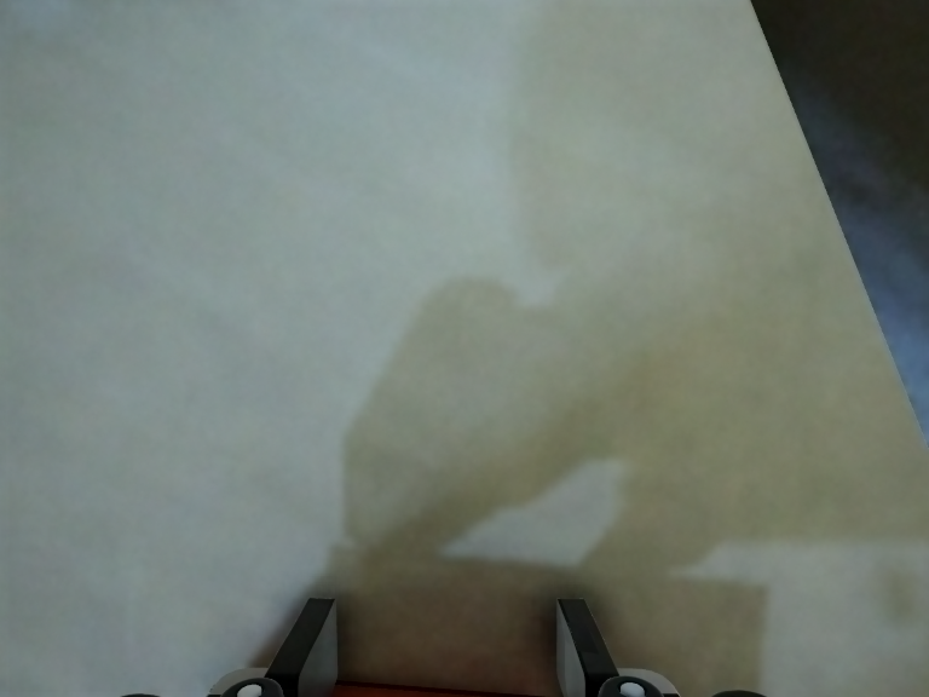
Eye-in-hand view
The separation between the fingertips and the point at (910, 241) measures 0.412 metres.
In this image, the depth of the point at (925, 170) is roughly 0.349 metres.
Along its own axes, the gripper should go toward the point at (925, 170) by 0.294 metres to the right and 0.189 metres up.
